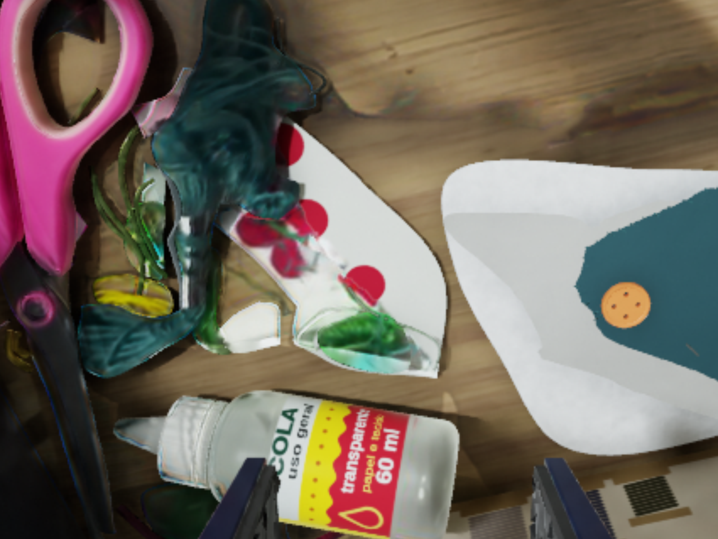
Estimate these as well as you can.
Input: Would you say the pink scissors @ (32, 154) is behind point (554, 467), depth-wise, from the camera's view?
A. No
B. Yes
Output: B
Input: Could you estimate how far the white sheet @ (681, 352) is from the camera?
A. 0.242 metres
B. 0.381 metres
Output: A
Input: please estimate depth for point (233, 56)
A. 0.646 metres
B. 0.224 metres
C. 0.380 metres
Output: B
